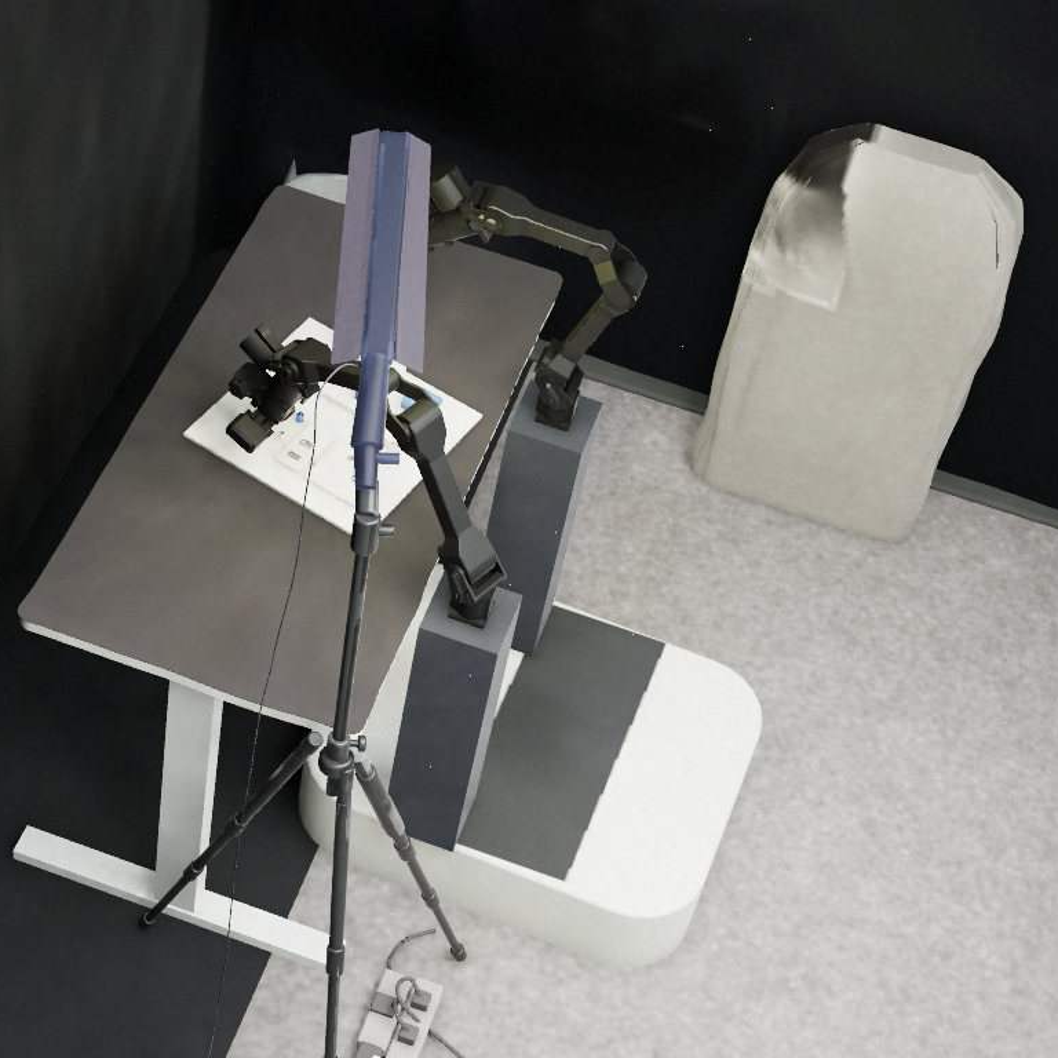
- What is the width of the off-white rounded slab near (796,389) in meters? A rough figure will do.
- 0.5 m
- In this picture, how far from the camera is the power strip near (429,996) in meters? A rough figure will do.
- 4.6 m
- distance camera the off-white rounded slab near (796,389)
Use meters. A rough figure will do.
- 5.3 m
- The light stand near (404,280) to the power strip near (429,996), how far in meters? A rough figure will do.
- 1.5 m
